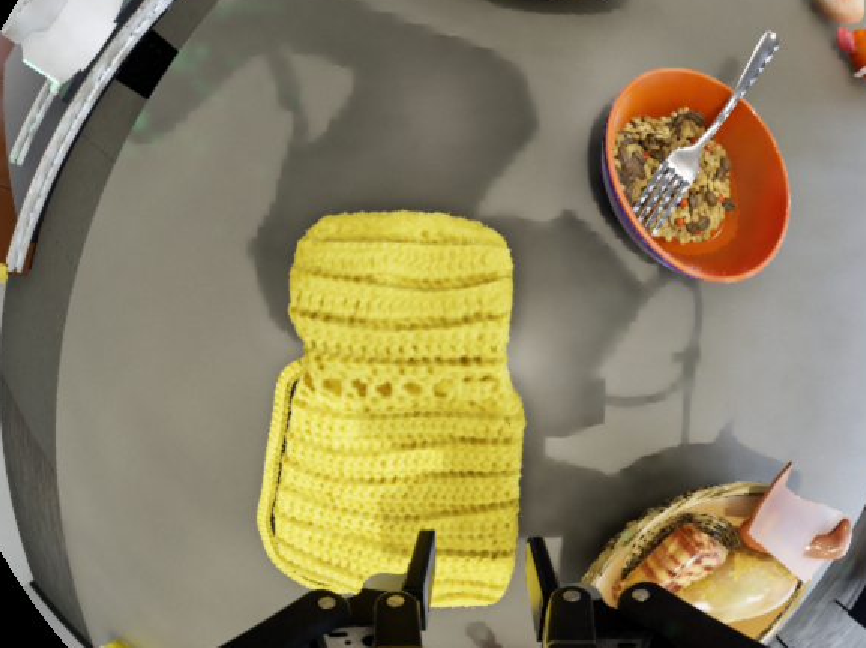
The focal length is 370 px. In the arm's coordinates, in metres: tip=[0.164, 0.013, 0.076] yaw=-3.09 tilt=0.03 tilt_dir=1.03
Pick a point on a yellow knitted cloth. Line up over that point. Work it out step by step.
Yellow knitted cloth: at (439, 290)
Spot straight below the gripper: (481, 461)
Error right in the picture ≈ -0.025 m
Error up in the picture ≈ 0.104 m
Picture right, in the arm's axes = (cos(yaw), sin(yaw)) = (cos(-3.09), sin(-3.09)) = (-0.999, -0.052)
Picture up, in the arm's axes = (-sin(yaw), cos(yaw)) = (0.052, -0.999)
Move = error right · picture right + error up · picture up = -0.025 · (-0.999, -0.052) + 0.104 · (0.052, -0.999) = (0.030, -0.103) m
New position = tip + move = (0.164, 0.013) + (0.030, -0.103) = (0.194, -0.090) m
Distance to move = √(0.030² + (-0.103)²) = 0.107 m
Already lined up (within 0.02 m)? 0.107 ≥ 0.02, so no
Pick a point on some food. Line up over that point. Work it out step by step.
Food: at (772, 522)
Spot straight below the gripper: (481, 461)
Error right in the picture ≈ 0.178 m
Error up in the picture ≈ -0.040 m
Picture right, in the arm's axes = (cos(yaw), sin(yaw)) = (cos(-3.09), sin(-3.09)) = (-0.999, -0.052)
Picture up, in the arm's axes = (-sin(yaw), cos(yaw)) = (0.052, -0.999)
Move = error right · picture right + error up · picture up = 0.178 · (-0.999, -0.052) + (-0.040) · (0.052, -0.999) = (-0.180, 0.031) m
New position = tip + move = (0.164, 0.013) + (-0.180, 0.031) = (-0.016, 0.044) m
Distance to move = √((-0.180)² + 0.031²) = 0.183 m
Already lined up (within 0.02 m)? 0.183 ≥ 0.02, so no
